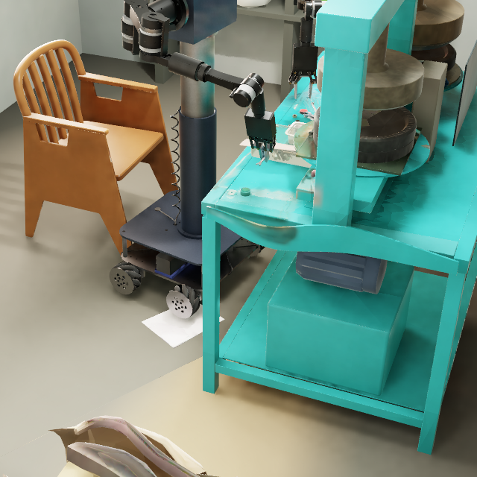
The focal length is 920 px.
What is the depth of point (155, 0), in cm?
338.0
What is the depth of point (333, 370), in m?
3.386
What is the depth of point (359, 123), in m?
2.750
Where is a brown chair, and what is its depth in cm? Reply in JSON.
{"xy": [121, 141], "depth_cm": 445.3}
